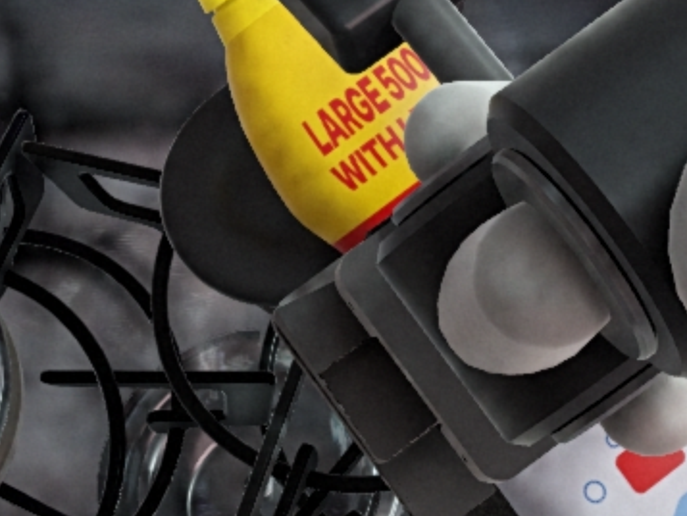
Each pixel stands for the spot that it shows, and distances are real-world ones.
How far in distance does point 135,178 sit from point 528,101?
0.346m

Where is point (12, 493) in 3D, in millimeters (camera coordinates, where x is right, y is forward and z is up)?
(-92, 807, -66)

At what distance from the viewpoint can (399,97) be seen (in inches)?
29.97

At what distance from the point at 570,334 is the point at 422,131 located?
7.3 centimetres

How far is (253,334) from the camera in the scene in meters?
0.918

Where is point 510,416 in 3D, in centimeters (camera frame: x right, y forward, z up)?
(3.3, 56.8, -3.1)

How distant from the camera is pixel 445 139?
57.3 cm

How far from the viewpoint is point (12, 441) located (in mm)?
806

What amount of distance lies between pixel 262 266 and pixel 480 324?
27.5 cm

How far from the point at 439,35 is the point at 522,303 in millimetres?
163

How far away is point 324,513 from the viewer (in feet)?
2.860

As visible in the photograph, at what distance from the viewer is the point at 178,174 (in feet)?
2.695

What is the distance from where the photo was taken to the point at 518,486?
76.7 cm

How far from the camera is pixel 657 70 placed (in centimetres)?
50.4

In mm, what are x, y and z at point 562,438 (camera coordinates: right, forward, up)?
(43, 574, -36)

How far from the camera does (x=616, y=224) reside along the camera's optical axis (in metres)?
0.497

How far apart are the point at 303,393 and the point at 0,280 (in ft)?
0.342
